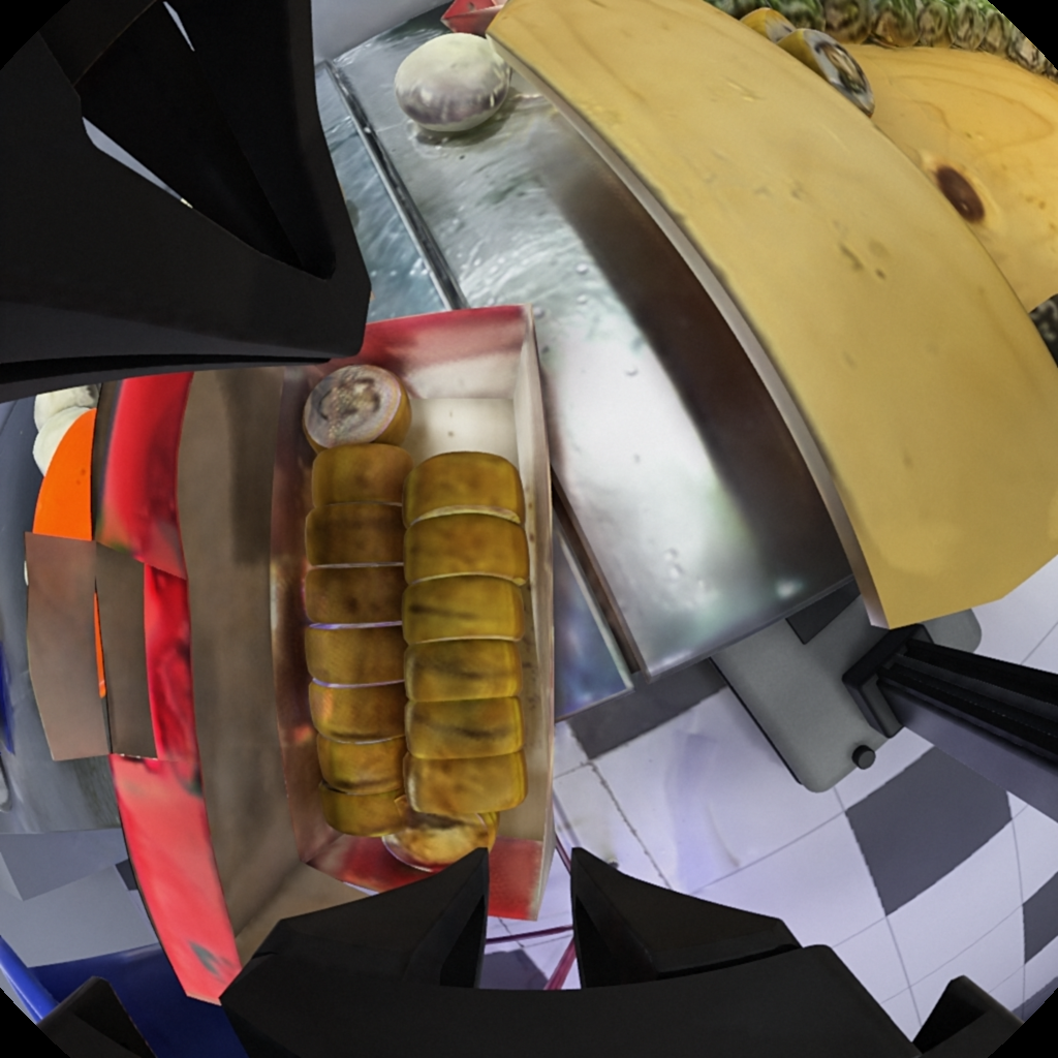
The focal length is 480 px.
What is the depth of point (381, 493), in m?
0.166
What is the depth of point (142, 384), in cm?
7.8
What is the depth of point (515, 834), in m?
0.184
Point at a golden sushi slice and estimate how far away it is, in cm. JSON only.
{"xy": [450, 662], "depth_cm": 15.1}
